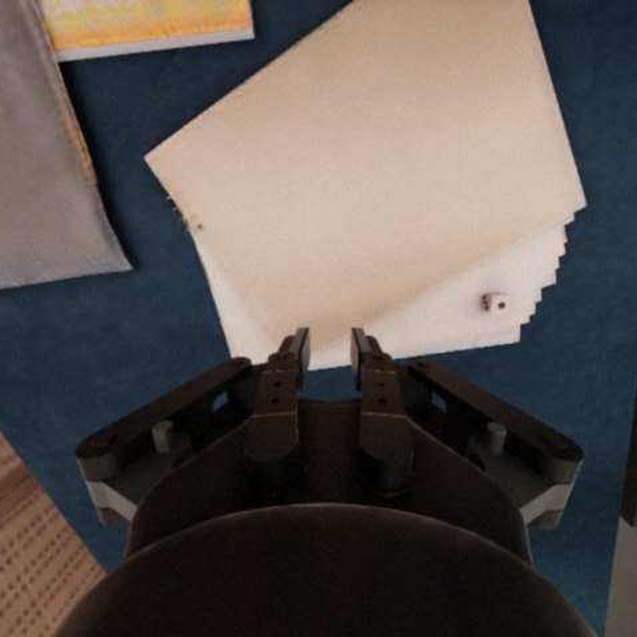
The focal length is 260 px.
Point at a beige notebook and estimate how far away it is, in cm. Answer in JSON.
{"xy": [284, 186], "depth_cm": 21.2}
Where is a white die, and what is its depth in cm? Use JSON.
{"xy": [503, 304], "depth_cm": 22.4}
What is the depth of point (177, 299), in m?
0.248
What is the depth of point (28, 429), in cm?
29.6
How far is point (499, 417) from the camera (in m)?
0.078
